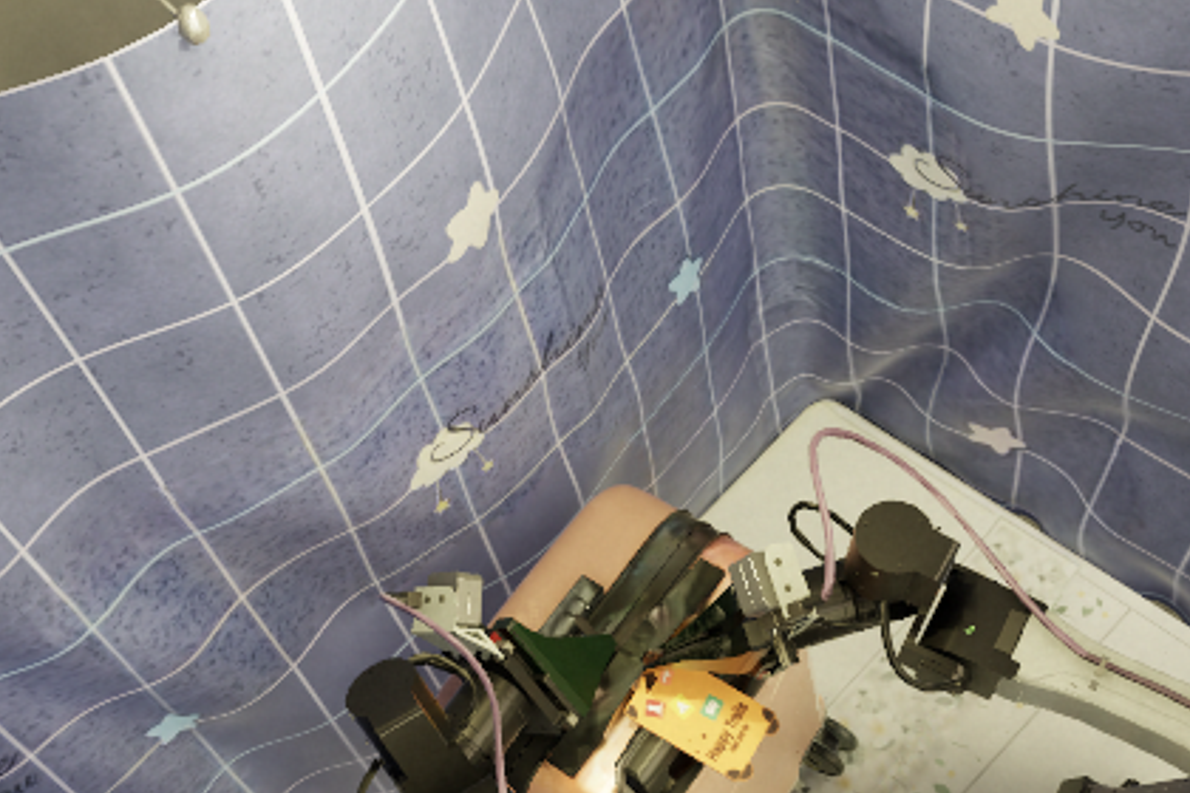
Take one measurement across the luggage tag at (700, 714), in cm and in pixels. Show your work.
Actual size ≈ 10.8 cm
Opposite edges: (637, 677), (756, 748)
Apparent size = √((756 - 637)² + (748 - 677)²) = 139 px
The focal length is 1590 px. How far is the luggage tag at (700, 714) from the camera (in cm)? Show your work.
Depth = focal length × actual size / apparent size = 1590 × 10.8 / 139 = 123.5 cm
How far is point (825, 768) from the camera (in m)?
1.61
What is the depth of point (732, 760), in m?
1.25
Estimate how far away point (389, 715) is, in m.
1.11
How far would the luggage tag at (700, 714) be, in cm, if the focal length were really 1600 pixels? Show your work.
Depth = focal length × actual size / apparent size = 1600 × 10.8 / 139 = 124.3 cm
